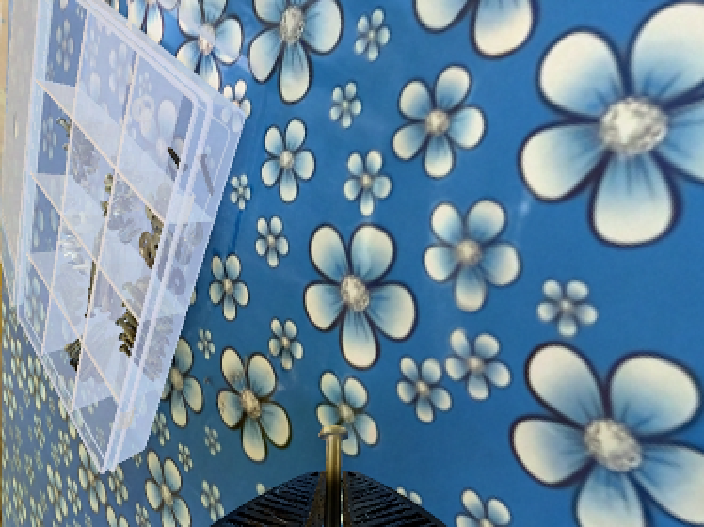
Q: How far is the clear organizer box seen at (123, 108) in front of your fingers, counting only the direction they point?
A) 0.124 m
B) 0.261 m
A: A) 0.124 m
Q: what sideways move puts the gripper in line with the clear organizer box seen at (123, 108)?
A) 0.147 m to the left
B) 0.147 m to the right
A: A) 0.147 m to the left
